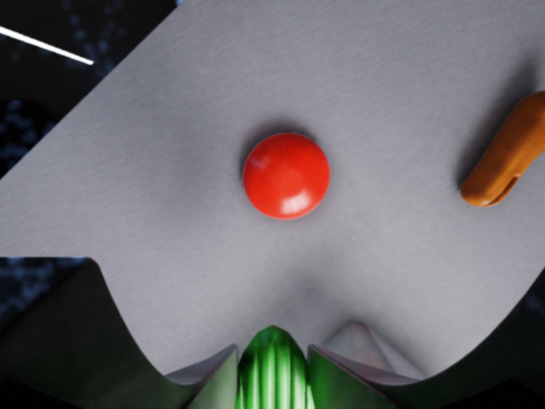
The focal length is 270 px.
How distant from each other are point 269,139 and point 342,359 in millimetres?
113

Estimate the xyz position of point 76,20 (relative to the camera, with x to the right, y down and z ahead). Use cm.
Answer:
(-39.8, -37.3, 53.7)

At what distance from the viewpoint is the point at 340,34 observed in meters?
0.15

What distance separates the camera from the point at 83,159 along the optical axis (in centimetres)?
15.2

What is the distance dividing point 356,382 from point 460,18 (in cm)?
19.1

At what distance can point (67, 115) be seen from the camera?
144 mm

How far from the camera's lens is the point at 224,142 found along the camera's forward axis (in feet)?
0.53

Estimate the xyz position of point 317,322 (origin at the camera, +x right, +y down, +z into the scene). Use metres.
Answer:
(0.033, 0.090, 0.211)

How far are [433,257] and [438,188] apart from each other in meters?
0.05

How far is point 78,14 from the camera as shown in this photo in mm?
534

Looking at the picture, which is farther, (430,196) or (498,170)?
(430,196)

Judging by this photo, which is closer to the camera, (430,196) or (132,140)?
(132,140)

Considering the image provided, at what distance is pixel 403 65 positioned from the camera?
0.16 metres

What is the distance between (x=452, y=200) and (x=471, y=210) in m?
0.02

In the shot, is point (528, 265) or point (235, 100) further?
point (528, 265)

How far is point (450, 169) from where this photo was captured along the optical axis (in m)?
0.19

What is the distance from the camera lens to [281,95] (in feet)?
0.51

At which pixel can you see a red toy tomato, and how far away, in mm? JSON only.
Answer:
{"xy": [273, 181], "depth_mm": 154}
